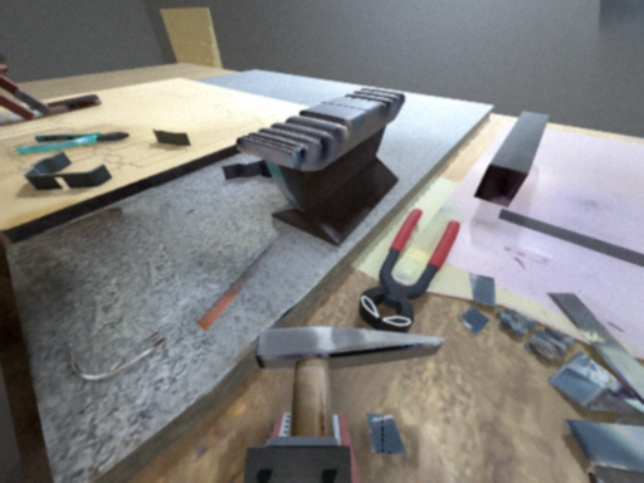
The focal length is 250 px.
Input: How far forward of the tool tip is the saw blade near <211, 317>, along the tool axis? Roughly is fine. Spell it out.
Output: Eight centimetres.
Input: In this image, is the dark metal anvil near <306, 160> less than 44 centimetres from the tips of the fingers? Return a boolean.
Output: True
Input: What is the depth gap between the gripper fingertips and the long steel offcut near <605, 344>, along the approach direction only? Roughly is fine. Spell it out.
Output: Eight centimetres.
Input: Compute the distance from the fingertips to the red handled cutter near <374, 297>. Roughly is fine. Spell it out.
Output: Thirteen centimetres.
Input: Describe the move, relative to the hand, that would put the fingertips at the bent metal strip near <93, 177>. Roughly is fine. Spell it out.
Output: Left by thirty-two centimetres, then up by twenty-one centimetres, then forward by twenty centimetres.
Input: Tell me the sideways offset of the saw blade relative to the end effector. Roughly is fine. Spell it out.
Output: Left by nine centimetres.
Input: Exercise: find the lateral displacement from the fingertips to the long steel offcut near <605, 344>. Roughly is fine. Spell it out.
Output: Right by twenty-seven centimetres.
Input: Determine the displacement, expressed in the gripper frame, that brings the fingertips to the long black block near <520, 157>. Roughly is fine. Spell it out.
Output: Right by twenty-eight centimetres, then up by twenty-three centimetres, then forward by nineteen centimetres.
